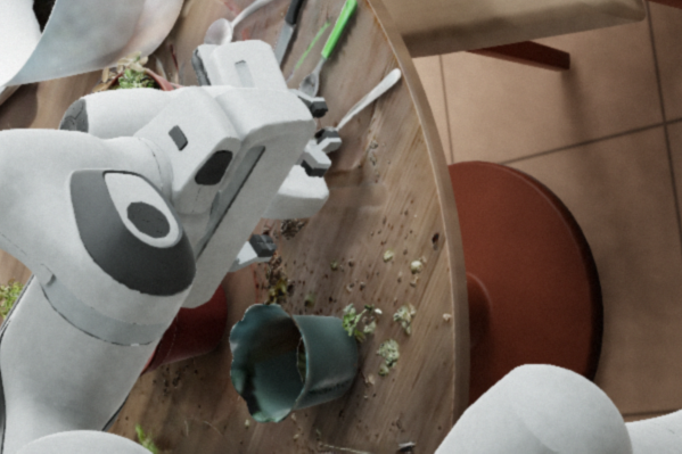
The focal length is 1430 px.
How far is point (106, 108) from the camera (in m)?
1.327
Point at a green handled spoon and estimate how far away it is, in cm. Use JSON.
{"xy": [344, 22], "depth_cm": 153.7}
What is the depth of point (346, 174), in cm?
153.1
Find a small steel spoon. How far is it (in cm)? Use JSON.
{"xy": [374, 96], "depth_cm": 150.0}
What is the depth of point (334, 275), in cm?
153.4
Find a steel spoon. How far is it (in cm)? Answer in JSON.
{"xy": [222, 26], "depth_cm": 168.7}
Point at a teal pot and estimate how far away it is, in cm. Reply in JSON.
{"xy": [288, 346], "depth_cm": 154.1}
